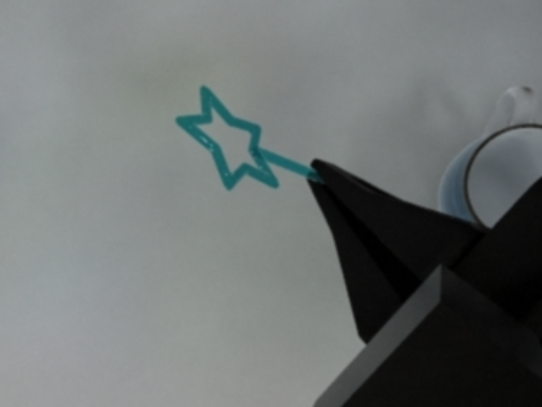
Query: What distance is the teal star-topped stick @ (222, 167) from the camera at? Measure in inches.
Result: 6.7 inches.
Query: What depth would a depth sensor at the camera report for pixel (361, 207)? Measure in inches.
Result: 7.4 inches.
Query: Please report the distance between the lens and pixel (526, 233). Measure in inches.
Result: 5.9 inches.
Query: Based on this photo, what's the distance between pixel (524, 248) and the teal star-topped stick @ (222, 167)? Measure in inches.
Result: 3.4 inches.
Query: How far into the scene is pixel (350, 232), counting from the camera? Measure in inches.
Result: 7.6 inches.
Query: How much distance separates the camera from pixel (398, 292)? Measure in inches.
Result: 6.7 inches.
Query: From where this photo was taken, how far away is pixel (363, 371)? Measure in inches.
Result: 3.9 inches.
Query: What is the distance between the camera and pixel (524, 248)? Measure in inches.
Result: 5.9 inches.
